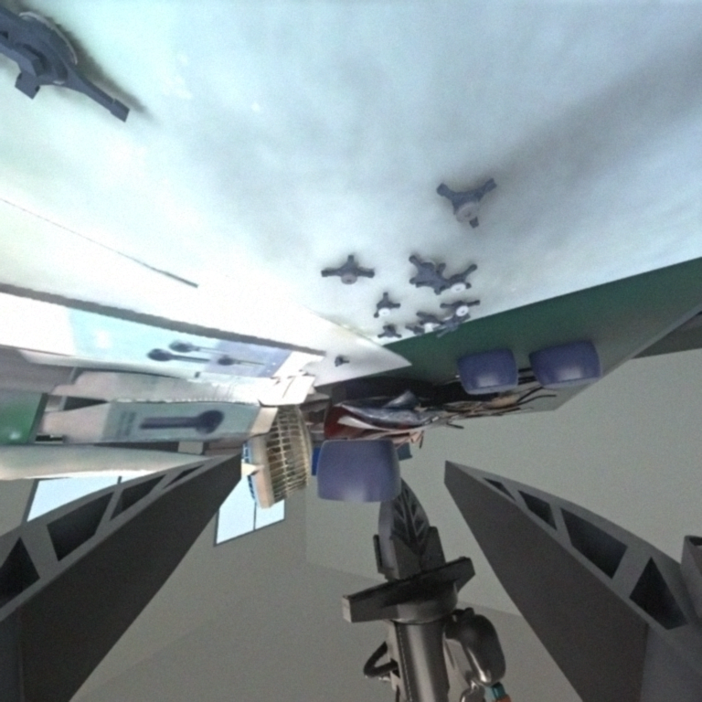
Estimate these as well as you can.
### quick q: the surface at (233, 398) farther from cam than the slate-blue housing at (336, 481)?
Yes.

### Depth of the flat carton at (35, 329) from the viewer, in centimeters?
20.1

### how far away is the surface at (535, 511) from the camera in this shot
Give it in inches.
3.0

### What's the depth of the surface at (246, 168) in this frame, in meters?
0.114

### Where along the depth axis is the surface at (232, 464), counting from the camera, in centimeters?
10.2

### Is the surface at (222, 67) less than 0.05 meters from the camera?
No.

